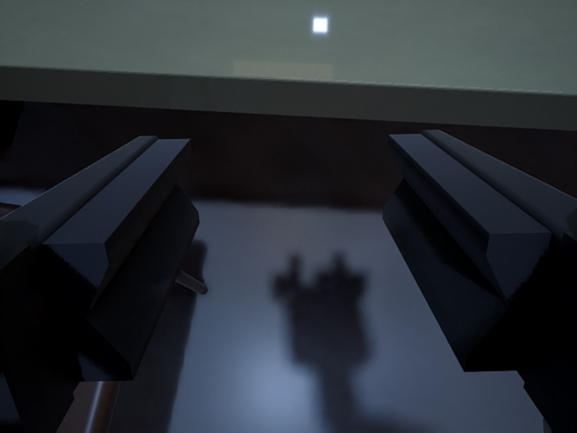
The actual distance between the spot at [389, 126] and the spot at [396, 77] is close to 34 inches.
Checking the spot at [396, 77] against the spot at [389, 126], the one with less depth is the spot at [396, 77].
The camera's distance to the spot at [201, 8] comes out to 11 inches.
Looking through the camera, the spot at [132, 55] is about 10 inches away.
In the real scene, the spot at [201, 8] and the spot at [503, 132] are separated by 40 inches, point to point.
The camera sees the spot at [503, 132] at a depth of 42 inches.
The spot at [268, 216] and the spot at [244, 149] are 7 inches apart.
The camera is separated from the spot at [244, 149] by 42 inches.
